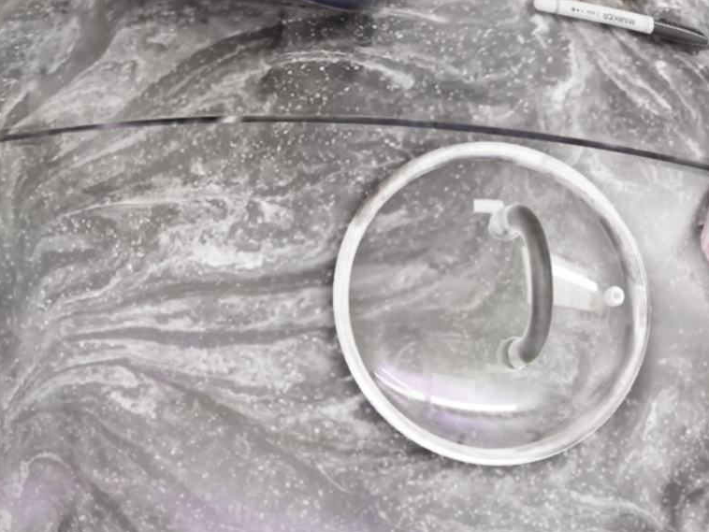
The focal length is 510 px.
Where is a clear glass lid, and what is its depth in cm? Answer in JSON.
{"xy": [499, 369], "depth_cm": 23.0}
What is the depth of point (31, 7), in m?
0.280
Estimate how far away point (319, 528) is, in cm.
24.9
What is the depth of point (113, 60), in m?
0.274
